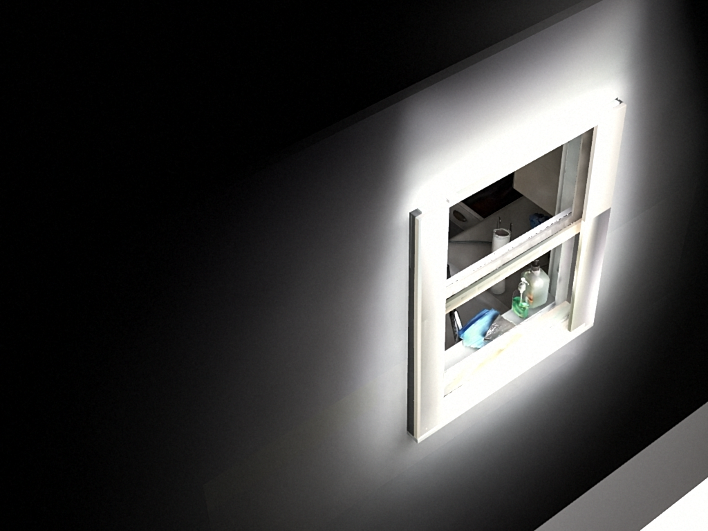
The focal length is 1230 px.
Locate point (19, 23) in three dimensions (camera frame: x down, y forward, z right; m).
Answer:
(-0.625, 3.172, -0.864)

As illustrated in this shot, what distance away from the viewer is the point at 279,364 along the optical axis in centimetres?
321.0

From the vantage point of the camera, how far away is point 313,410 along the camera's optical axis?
343.2cm

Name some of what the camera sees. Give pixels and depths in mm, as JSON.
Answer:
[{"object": "green soap bottle", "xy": [524, 302], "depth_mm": 4119}, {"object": "blue cloth", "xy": [469, 334], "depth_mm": 4118}]

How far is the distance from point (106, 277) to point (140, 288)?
108mm

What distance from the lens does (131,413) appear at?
2.935 m

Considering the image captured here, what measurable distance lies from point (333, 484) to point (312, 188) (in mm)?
1174

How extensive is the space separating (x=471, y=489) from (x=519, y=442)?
0.242m

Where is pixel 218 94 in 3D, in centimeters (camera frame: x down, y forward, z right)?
(-40.7, 292.6, -32.3)

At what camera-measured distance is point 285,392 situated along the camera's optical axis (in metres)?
3.298

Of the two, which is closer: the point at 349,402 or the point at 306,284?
the point at 306,284

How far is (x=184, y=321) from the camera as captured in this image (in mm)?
2875

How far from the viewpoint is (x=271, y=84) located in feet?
9.677

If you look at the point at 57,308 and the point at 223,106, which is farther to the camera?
the point at 223,106

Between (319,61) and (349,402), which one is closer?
(319,61)

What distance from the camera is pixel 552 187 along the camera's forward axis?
417.3cm

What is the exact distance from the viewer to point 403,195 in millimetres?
3153

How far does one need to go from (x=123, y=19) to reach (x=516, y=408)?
1.935 meters
